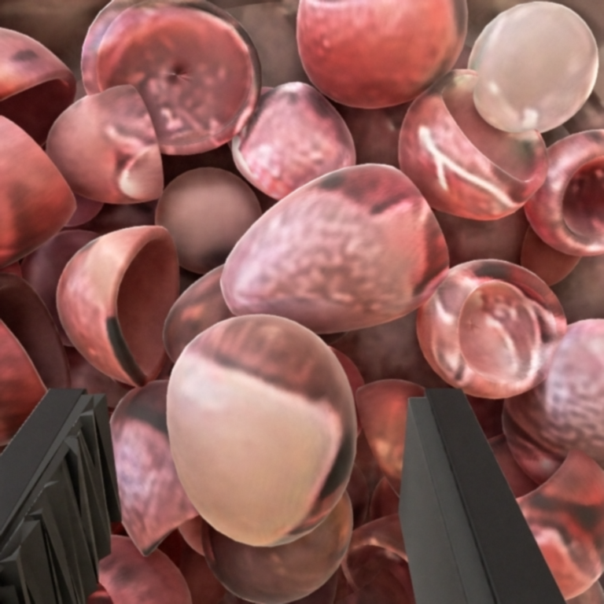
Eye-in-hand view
The move that takes the tool tip to the spot at pixel 171,1, in its own frame, is 0.9 inches left, 3.0 inches up and 2.7 inches forward.
Straight-line range from the fingertips to the spot at pixel 355,202: 2.1 inches.
The left/right displacement of the spot at pixel 340,152 relative to the tool tip is 0.7 inches right.
